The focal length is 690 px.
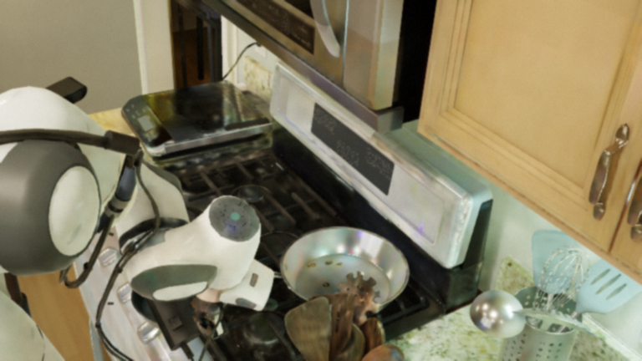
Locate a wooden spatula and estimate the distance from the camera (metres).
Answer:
[314, 338], 1.057 metres

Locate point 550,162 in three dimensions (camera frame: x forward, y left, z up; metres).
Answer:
(0.873, -0.288, 0.023)

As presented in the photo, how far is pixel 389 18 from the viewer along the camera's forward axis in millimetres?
967

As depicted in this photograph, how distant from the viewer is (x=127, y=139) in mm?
562

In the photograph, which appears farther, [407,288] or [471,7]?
[407,288]

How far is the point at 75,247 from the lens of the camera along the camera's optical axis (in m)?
0.521

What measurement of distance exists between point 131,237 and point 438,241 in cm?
68.3

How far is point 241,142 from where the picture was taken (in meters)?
1.986

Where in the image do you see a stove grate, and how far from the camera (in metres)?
[221,171], 1.818 metres

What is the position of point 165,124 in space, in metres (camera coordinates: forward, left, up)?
(1.947, 0.435, 0.158)

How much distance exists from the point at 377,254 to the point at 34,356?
1.023 m

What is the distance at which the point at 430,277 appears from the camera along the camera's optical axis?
146.5 centimetres

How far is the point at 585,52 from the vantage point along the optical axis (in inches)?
30.95

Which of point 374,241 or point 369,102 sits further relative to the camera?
point 374,241

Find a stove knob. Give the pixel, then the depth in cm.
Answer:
(114,254), 152.0 cm

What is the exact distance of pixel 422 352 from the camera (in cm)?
135.3

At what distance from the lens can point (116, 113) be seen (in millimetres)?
2110

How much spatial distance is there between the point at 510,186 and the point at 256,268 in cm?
38.4

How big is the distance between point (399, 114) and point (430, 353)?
52.8cm

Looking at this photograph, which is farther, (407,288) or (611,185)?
(407,288)
